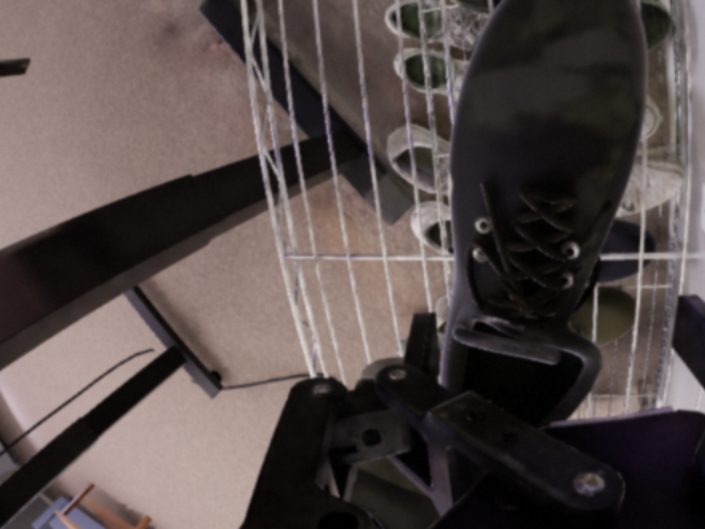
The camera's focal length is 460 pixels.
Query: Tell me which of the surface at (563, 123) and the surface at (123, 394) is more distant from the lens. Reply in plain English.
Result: The surface at (123, 394), I'd say.
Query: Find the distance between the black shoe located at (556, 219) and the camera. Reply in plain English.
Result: 18.1 centimetres or so.
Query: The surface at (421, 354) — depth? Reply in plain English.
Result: 12.5 centimetres from the camera.
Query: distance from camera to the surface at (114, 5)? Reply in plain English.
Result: Maybe 110.8 centimetres.
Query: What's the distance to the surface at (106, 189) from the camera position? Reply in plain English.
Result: Its depth is about 139.8 centimetres.
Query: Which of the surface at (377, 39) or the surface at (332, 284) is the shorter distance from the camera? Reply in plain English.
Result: The surface at (377, 39) sits closer.
